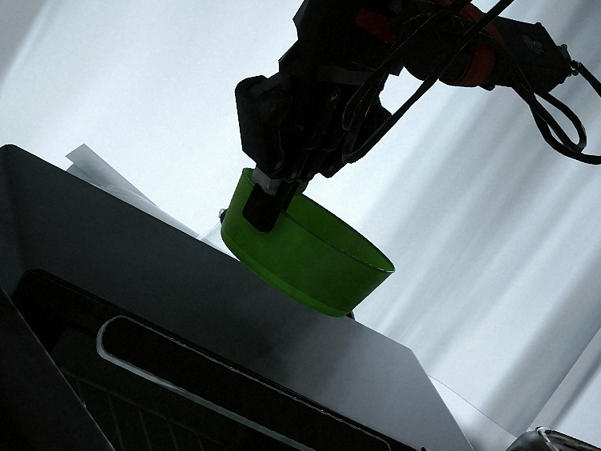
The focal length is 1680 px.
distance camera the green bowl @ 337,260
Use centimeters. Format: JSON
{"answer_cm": 104.3}
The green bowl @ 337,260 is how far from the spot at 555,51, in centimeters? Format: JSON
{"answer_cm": 18.5}
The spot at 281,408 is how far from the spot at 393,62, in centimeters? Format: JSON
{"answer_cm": 26.7}
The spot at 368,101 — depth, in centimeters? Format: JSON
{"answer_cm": 82.5}
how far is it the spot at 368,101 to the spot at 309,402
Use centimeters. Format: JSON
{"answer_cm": 26.5}
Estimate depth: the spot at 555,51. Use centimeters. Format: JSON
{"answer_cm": 99.6}
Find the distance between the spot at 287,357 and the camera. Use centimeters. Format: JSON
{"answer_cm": 107.9}
